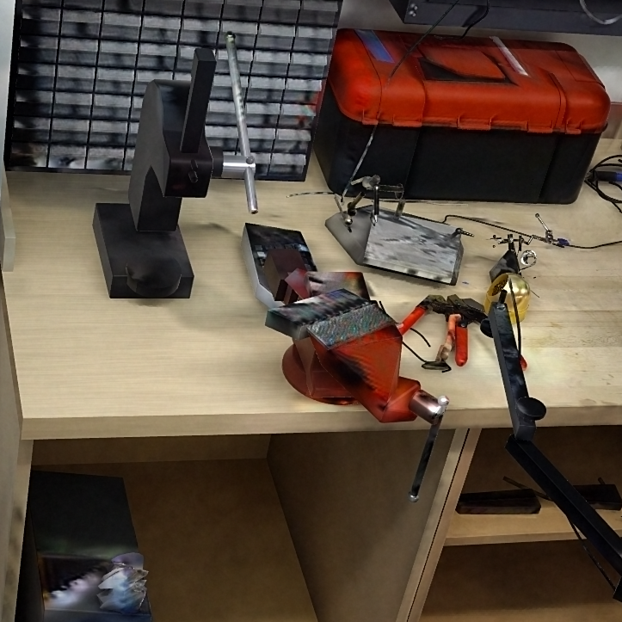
does the camera sit more than 4 feet from the crimping pliers near <432, 303>
Answer in JSON. Answer: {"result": true}
If I'm looking through this camera, how far away is pixel <21, 379>? (Unit: feet) Round it. Answer in JSON. Answer: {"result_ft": 7}
What distance separates the red bench vise near <329, 358> from the camera? (Unit: feet) Round it. Answer in JSON. Answer: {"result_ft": 7}
Is pixel <508, 553> or the mottled grey slab near <412, 255> the nearer one? Answer in JSON. Answer: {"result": "mottled grey slab near <412, 255>"}
